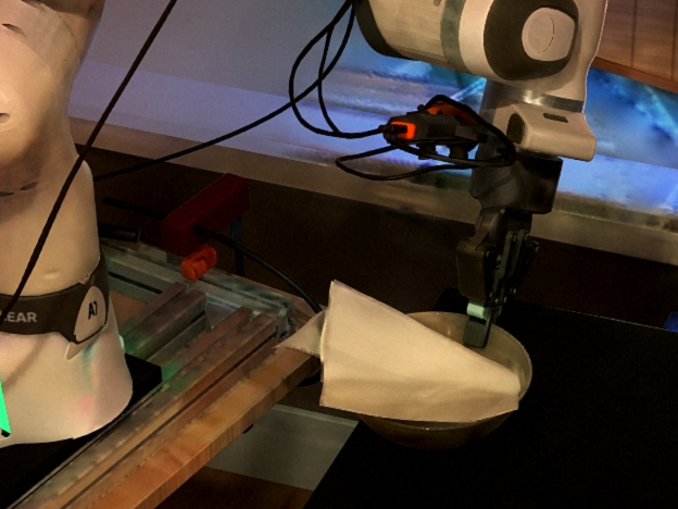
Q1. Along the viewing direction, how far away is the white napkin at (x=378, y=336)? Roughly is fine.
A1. 2.1 m

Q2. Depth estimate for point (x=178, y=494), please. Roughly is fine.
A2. 3.3 m

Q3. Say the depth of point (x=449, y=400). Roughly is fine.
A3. 2.1 m

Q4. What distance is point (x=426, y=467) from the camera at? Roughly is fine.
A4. 2.1 m

